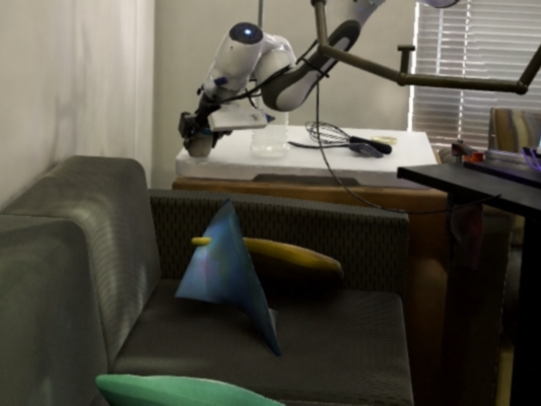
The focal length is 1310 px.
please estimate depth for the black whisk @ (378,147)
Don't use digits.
Ten feet.

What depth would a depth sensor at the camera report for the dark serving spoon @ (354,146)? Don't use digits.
Ten feet.

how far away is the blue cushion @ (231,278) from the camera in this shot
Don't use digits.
Eight feet.

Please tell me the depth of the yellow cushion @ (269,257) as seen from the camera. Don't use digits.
Eight feet.

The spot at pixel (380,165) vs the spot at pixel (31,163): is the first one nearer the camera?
No.

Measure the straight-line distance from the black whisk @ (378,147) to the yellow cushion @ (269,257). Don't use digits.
Two feet.

